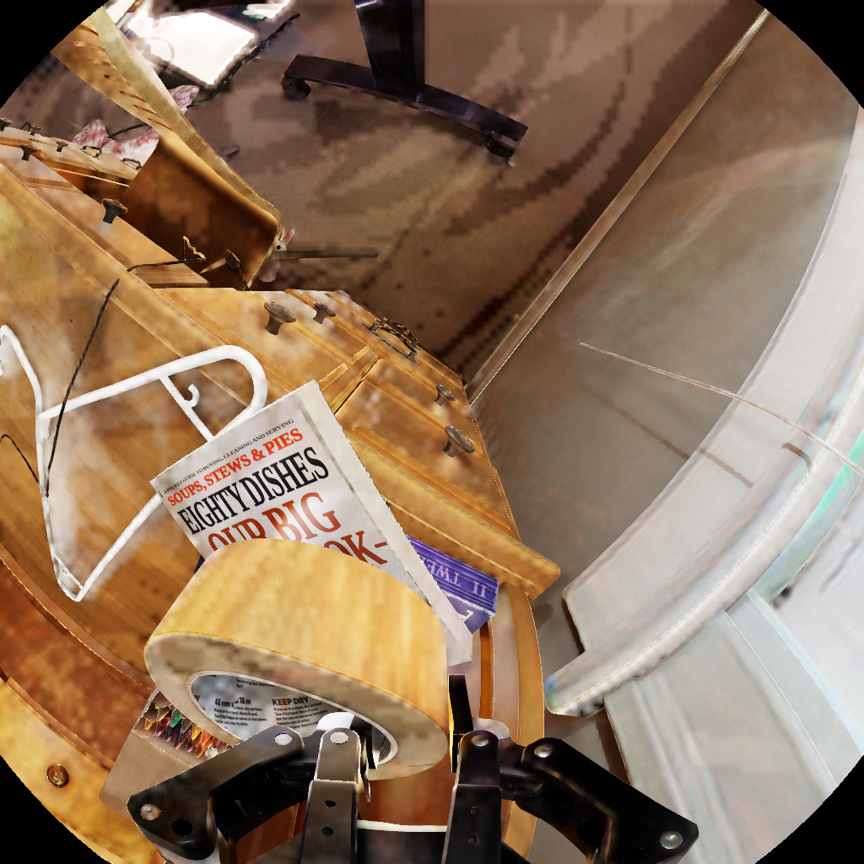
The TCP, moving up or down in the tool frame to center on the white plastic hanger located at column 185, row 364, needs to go 14.4cm up.
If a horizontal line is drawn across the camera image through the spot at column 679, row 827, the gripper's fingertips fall above it.
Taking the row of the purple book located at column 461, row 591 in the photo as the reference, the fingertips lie below it.
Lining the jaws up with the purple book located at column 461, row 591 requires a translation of 2.3cm right and 1.7cm up.
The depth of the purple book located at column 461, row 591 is 19.9cm.
